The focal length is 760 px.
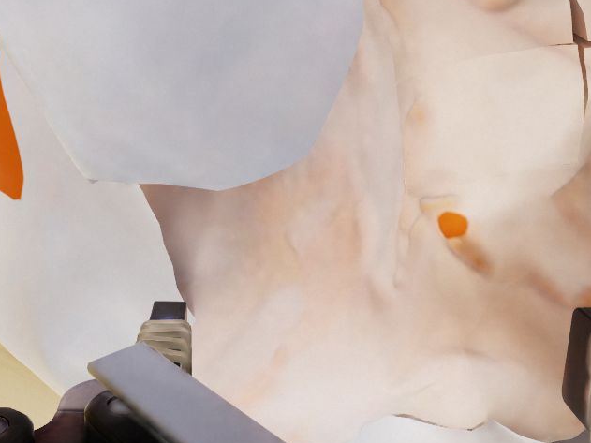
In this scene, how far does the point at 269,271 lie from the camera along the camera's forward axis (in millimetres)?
210

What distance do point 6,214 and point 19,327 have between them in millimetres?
41

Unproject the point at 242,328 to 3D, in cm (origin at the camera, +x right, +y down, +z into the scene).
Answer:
(-1.6, 3.1, 22.3)

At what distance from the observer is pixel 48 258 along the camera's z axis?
0.797ft

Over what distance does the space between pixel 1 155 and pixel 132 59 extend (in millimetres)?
130

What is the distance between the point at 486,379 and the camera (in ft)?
0.784

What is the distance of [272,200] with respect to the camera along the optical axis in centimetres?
20.2

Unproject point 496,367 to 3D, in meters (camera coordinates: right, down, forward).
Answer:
(0.060, 0.044, 0.240)

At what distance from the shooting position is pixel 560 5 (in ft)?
0.733

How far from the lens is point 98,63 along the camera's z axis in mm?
131

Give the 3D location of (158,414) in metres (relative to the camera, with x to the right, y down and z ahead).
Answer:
(-0.018, 0.025, 0.096)

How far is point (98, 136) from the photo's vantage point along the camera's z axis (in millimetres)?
128

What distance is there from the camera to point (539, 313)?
0.864 ft

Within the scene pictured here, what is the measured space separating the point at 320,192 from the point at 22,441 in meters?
0.110

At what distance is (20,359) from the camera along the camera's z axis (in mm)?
275

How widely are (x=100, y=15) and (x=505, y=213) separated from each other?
16.9 centimetres
